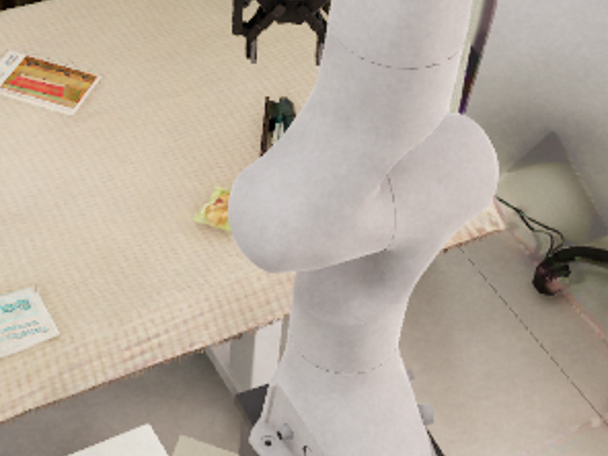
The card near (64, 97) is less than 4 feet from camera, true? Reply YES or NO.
NO
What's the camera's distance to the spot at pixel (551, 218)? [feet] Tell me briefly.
Somewhere near 8.9 feet.
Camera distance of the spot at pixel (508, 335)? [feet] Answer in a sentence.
That's 8.1 feet.
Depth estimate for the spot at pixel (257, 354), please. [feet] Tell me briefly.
About 7.2 feet.
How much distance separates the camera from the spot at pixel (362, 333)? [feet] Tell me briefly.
About 4.2 feet from the camera.
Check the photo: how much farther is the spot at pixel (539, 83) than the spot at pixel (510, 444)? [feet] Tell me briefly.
2.3 feet, approximately.
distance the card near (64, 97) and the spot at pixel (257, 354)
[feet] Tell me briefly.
Looks like 2.0 feet.
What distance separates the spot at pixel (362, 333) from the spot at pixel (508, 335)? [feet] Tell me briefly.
About 4.1 feet, straight-line.
